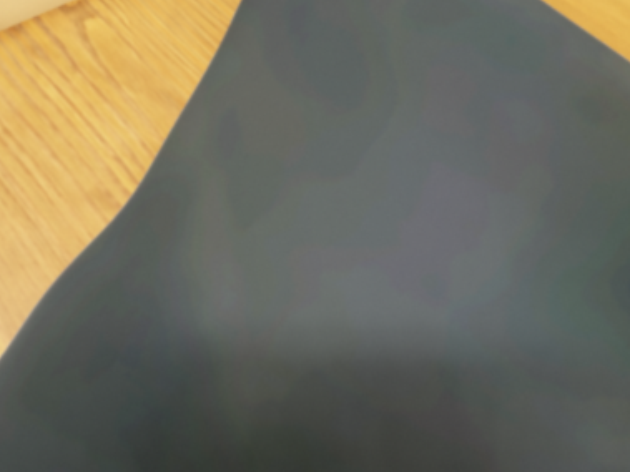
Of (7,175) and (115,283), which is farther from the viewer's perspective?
(7,175)

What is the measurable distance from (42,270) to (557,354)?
0.840ft

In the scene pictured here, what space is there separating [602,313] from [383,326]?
3.4 centimetres

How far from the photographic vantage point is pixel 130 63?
36.9cm

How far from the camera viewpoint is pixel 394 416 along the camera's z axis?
10.0cm

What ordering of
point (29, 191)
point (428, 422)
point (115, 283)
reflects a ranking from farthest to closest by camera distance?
point (29, 191)
point (115, 283)
point (428, 422)

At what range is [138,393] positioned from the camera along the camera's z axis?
0.378 feet

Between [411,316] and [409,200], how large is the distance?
2.0 centimetres

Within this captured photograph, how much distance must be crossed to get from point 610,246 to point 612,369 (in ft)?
0.065

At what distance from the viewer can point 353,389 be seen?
0.103 m

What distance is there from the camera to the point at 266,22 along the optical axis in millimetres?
126

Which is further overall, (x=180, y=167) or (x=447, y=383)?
(x=180, y=167)

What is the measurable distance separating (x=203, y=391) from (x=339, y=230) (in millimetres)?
33

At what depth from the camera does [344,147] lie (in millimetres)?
117

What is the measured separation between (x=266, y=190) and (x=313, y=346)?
2.8 cm

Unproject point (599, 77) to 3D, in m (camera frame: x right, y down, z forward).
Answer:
(0.049, -0.028, 0.117)

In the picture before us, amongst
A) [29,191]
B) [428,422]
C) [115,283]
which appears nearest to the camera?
[428,422]

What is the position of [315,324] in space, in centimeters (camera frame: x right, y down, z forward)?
(0.0, 1.4, 10.8)

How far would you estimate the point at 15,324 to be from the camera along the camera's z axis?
0.296 m

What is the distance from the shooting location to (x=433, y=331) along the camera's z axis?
103mm

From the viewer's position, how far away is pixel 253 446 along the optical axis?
10.5cm

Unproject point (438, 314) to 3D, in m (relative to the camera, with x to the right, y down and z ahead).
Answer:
(0.019, 0.012, 0.104)
